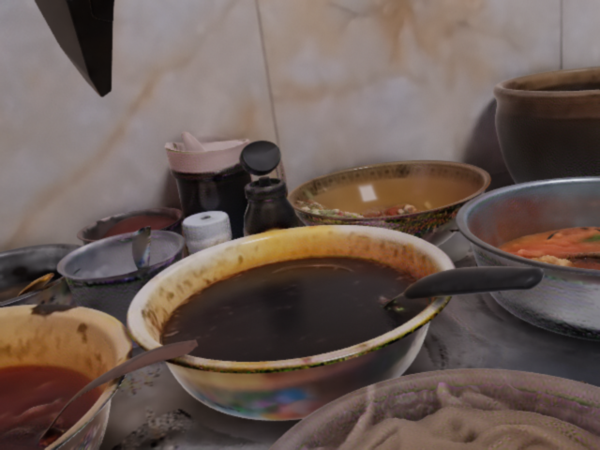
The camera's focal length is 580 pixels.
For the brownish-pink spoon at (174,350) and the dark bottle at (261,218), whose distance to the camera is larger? The dark bottle
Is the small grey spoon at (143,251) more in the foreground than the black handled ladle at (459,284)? No
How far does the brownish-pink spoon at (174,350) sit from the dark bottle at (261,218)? 22.5 cm
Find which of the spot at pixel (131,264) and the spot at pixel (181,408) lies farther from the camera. The spot at pixel (131,264)
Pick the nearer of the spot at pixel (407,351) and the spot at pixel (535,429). The spot at pixel (535,429)
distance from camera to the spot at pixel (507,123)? 63.7 cm
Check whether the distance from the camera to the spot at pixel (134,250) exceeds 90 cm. No
